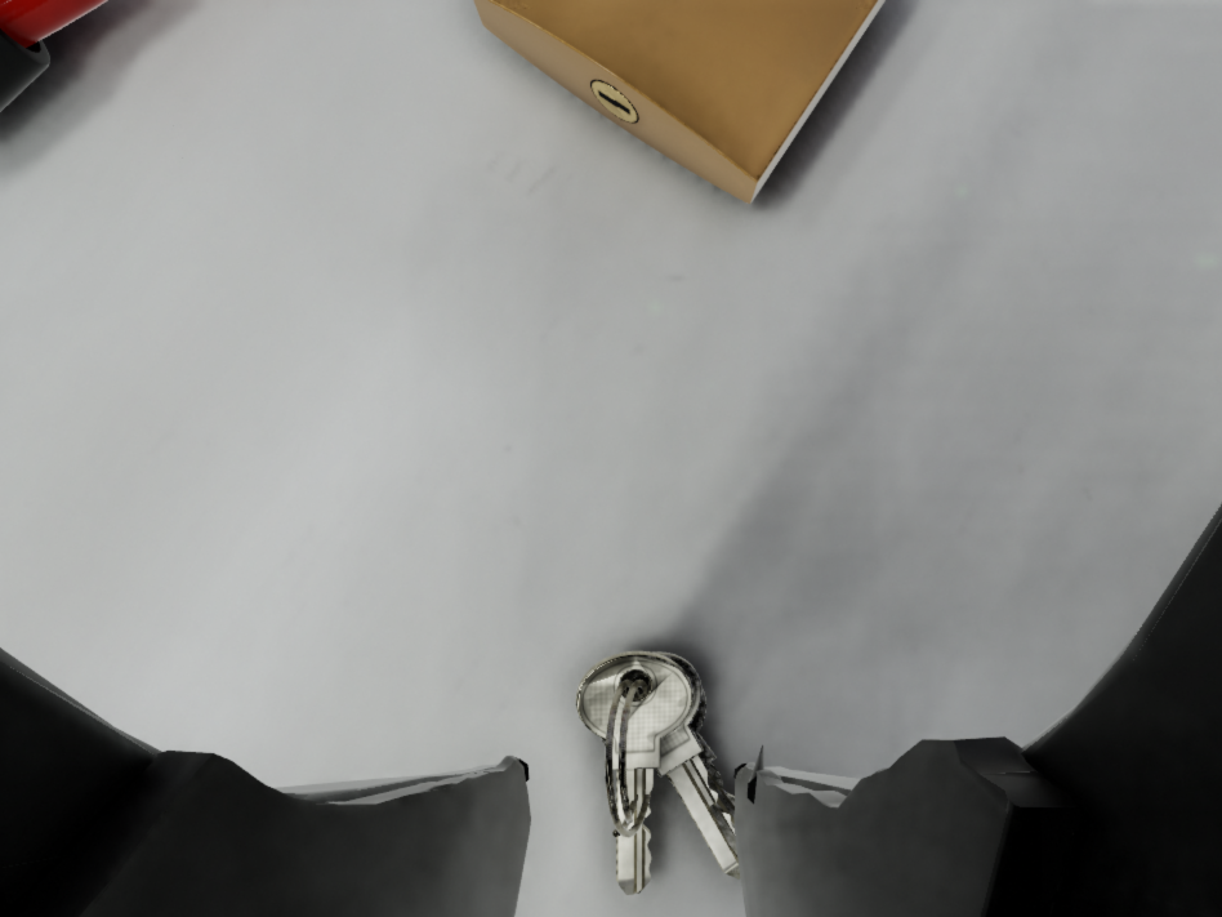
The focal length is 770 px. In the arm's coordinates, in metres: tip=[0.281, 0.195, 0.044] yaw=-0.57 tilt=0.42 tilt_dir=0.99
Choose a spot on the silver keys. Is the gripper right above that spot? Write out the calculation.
Silver keys: pixel (625, 726)
Where the gripper would land: (632, 706)
Gap right in the picture ≈ -0.001 m
Gap up in the picture ≈ 0.001 m
Picture right, in the arm's axes = (cos(yaw), sin(yaw)) = (cos(-0.57), sin(-0.57)) = (0.842, -0.540)
Picture up, in the arm's axes = (-sin(yaw), cos(yaw)) = (0.540, 0.842)
Move = gap right * picture right + gap up * picture up = -0.001 * (0.842, -0.540) + 0.001 * (0.540, 0.842) = (0.000, 0.001) m
Goal = tip + move = (0.281, 0.195) + (0.000, 0.001) = (0.281, 0.196) m
Length of the move = sqrt(0.000^2 + 0.001^2) = 0.001 m
Lined up (within 0.02 m)? 0.001 < 0.02, so yes
